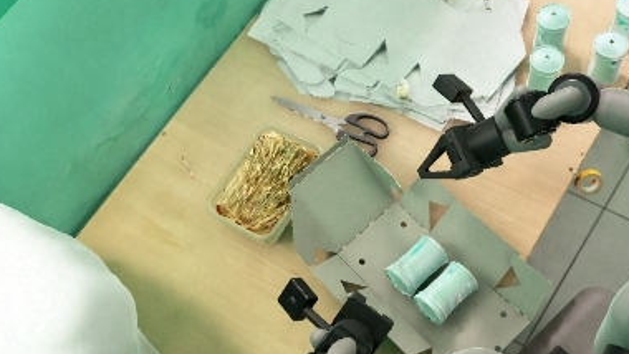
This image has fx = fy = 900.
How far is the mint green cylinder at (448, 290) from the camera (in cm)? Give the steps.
Physical size: about 6.3 cm
Edge pixels: (437, 302), (468, 271)
Apparent size = sqrt((468 - 437)^2 + (302 - 271)^2) = 44 px
Distance from the camera = focal length * physical size / apparent size = 900 * 6.3 / 44 = 128.9 cm
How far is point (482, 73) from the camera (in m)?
1.458
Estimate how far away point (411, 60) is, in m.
1.492
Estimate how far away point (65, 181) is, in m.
1.354
